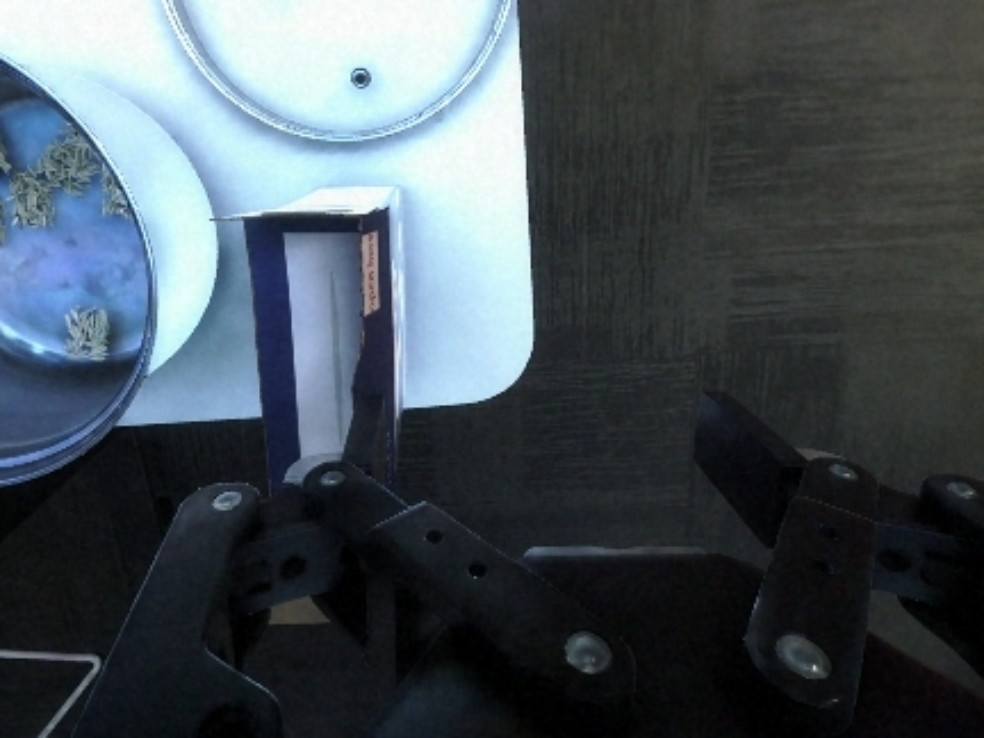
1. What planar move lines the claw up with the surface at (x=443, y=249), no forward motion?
0.9 inches to the left, then 0.7 inches up.
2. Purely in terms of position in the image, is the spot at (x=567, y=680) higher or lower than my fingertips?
Lower.
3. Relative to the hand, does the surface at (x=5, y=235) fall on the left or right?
Left.
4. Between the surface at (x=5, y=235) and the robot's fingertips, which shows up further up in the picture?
The surface at (x=5, y=235).
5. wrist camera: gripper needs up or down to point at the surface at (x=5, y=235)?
Up.
